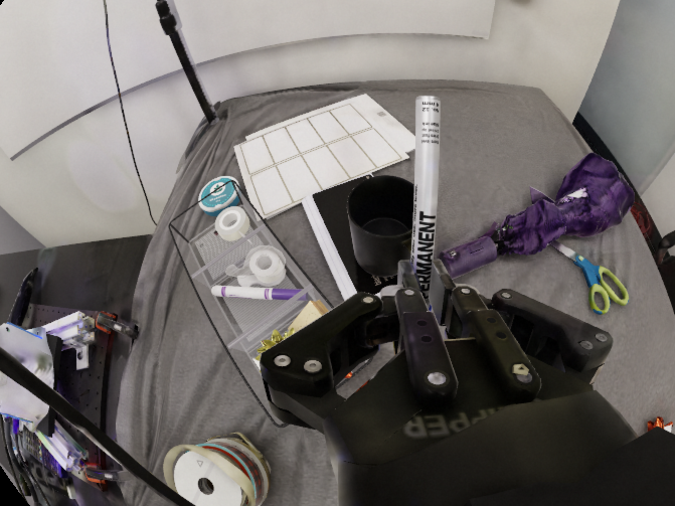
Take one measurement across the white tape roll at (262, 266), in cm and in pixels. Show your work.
Actual size: about 5.1 cm
Edge pixels: (255, 247), (255, 284)
Size in pixels = 284 - 247 = 37 px
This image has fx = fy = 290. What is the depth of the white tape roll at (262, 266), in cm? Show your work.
Distance from the camera = focal length * actual size / size in pixels = 290 * 5.1 / 37 = 40.0 cm
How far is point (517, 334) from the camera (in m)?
0.12
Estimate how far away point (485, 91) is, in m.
0.64
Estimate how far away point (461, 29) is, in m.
0.54
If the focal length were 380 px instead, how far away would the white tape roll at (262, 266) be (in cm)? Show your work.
Distance from the camera = focal length * actual size / size in pixels = 380 * 5.1 / 37 = 52.4 cm
